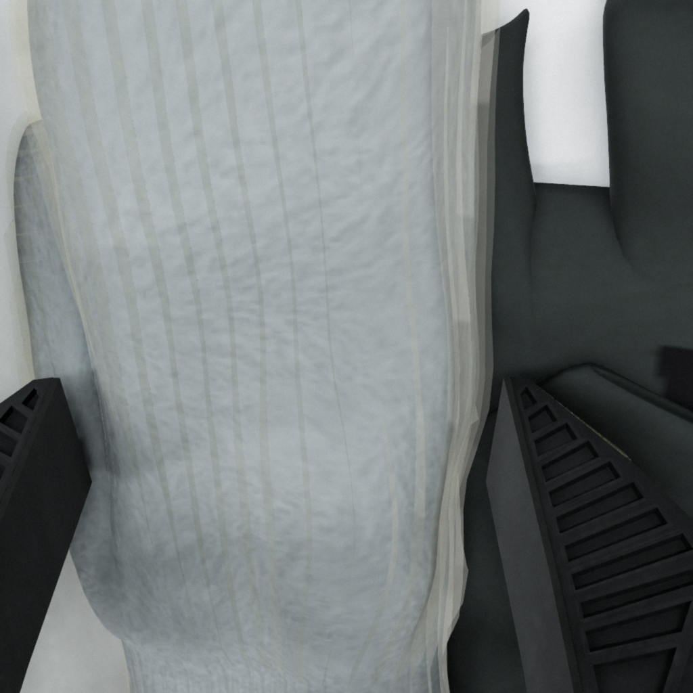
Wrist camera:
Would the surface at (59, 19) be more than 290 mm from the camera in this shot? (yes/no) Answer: No.
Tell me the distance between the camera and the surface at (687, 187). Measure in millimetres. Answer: About 118 mm.
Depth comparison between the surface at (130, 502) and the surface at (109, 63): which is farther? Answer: The surface at (130, 502).
